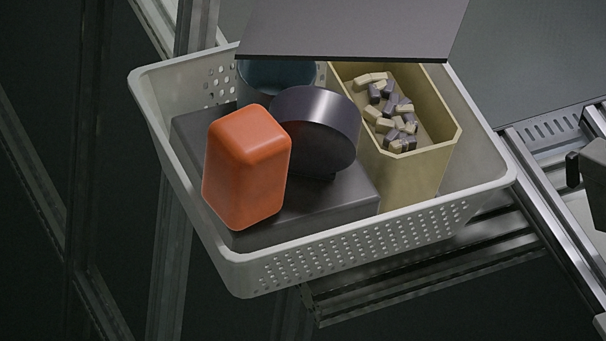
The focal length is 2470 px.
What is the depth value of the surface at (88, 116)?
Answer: 282 cm
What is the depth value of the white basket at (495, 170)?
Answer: 229 cm
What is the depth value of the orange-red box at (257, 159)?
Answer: 215 cm
